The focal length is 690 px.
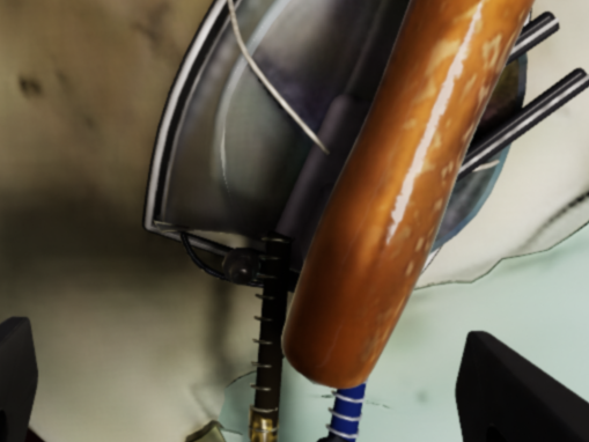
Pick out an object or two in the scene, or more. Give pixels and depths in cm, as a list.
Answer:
- iron [303,94]: 23.0 cm

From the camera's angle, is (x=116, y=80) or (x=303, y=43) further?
(x=116, y=80)

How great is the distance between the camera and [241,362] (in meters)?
0.329

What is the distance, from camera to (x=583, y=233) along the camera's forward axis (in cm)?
31.7

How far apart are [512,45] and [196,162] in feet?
0.391

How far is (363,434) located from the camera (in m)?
0.339

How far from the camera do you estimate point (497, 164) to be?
0.247m

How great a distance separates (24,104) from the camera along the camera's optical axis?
27.1 cm

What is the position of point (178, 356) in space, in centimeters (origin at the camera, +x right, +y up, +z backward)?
(-5.5, -6.3, -32.5)

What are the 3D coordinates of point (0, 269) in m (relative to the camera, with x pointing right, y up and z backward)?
(-0.130, -0.021, -0.299)

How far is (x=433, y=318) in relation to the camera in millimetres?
323

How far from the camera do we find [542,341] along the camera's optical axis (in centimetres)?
33.2

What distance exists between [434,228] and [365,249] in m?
0.021

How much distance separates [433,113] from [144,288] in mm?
172

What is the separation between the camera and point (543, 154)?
30.2 cm

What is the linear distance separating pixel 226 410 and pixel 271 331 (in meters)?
0.112
